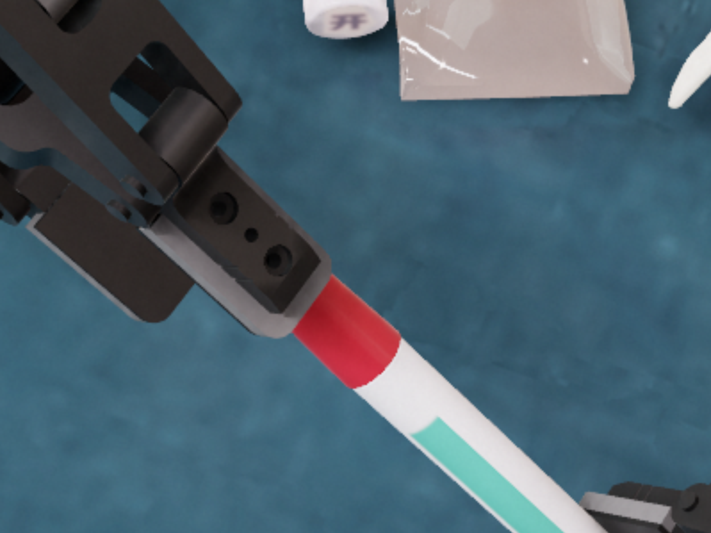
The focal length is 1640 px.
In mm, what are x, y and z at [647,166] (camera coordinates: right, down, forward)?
(119, -41, 661)

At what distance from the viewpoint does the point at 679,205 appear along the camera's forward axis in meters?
0.655

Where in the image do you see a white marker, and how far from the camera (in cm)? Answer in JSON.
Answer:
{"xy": [458, 432], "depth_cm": 38.9}

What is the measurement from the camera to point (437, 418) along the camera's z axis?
386 millimetres

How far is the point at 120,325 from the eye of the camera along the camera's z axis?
0.633 m

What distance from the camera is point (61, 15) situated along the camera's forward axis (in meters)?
0.283

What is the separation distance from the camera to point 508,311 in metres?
0.638

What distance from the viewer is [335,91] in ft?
2.193

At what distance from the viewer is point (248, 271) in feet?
1.078

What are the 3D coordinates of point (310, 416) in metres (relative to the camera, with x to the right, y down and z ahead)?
(-0.016, 0.056, 0.623)

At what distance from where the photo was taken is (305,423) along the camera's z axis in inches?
24.47
